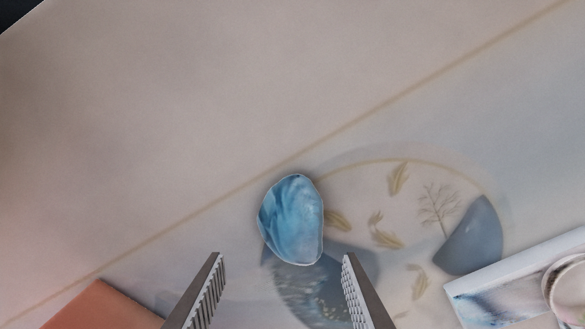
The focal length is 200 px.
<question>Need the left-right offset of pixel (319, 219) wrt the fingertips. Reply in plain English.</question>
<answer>The lateral offset of pixel (319, 219) from the gripper fingertips is 26 mm to the right.</answer>
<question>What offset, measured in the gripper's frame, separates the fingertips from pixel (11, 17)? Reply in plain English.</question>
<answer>Measured from the fingertips in the gripper frame, pixel (11, 17) lies 274 mm to the left, 186 mm up and 116 mm forward.</answer>
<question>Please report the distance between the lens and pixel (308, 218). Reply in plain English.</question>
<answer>The estimated depth of pixel (308, 218) from the camera is 146 mm.</answer>
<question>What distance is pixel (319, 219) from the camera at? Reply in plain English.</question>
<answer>The depth of pixel (319, 219) is 148 mm.</answer>
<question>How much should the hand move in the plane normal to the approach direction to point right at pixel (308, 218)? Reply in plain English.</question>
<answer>In the plane at right angles to the fingers, the tool must move to align with pixel (308, 218) by 18 mm to the right and 24 mm up.</answer>
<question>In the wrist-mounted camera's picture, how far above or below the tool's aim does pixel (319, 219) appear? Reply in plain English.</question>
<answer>On the wrist cam picture, pixel (319, 219) is away from where the fingers aim, vertically, by 23 mm up.</answer>
